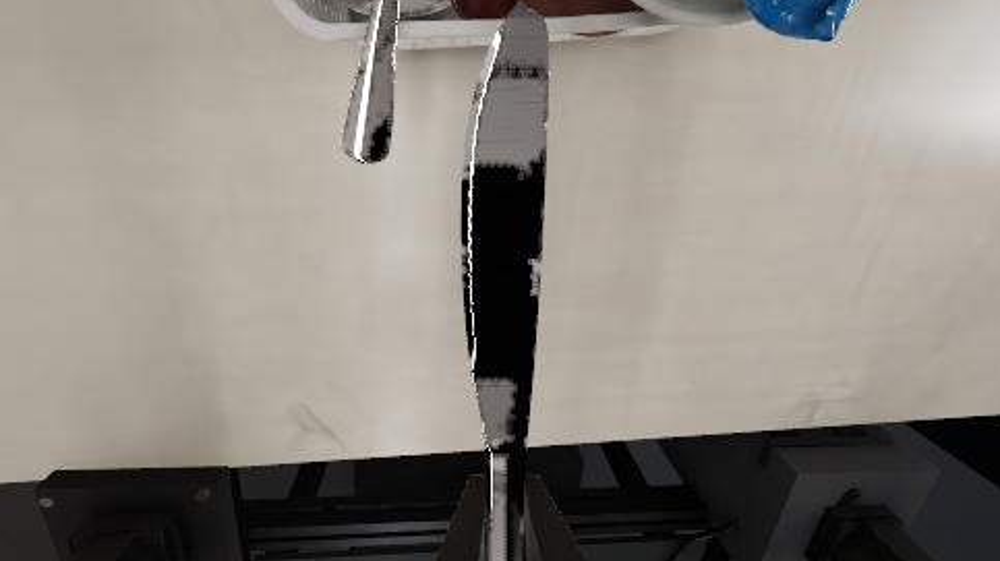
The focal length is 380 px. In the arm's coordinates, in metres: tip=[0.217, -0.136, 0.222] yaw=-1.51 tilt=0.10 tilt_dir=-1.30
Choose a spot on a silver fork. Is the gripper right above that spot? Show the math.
Silver fork: pixel (365, 94)
Spot straight below the gripper: (466, 266)
Offset right in the image ≈ -0.042 m
Offset up in the image ≈ 0.113 m
Image right, in the arm's axes = (cos(yaw), sin(yaw)) = (cos(-1.51), sin(-1.51)) = (0.061, -0.998)
Image up, in the arm's axes = (-sin(yaw), cos(yaw)) = (0.998, 0.061)
Move = offset right · image right + offset up · image up = -0.042 · (0.061, -0.998) + 0.113 · (0.998, 0.061) = (0.110, 0.049) m
Goal = tip + move = (0.217, -0.136) + (0.110, 0.049) = (0.327, -0.087) m
Distance to move = √(0.110² + 0.049²) = 0.120 m
Lined up (within 0.02 m)? 0.120 ≥ 0.02, so no
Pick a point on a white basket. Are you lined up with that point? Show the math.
White basket: pixel (357, 34)
Spot straight below the gripper: (466, 266)
Offset right in the image ≈ -0.044 m
Offset up in the image ≈ 0.134 m
Image right, in the arm's axes = (cos(yaw), sin(yaw)) = (cos(-1.51), sin(-1.51)) = (0.061, -0.998)
Image up, in the arm's axes = (-sin(yaw), cos(yaw)) = (0.998, 0.061)
Move = offset right · image right + offset up · image up = -0.044 · (0.061, -0.998) + 0.134 · (0.998, 0.061) = (0.131, 0.052) m
Goal = tip + move = (0.217, -0.136) + (0.131, 0.052) = (0.348, -0.084) m
Distance to move = √(0.131² + 0.052²) = 0.141 m
Lined up (within 0.02 m)? 0.141 ≥ 0.02, so no
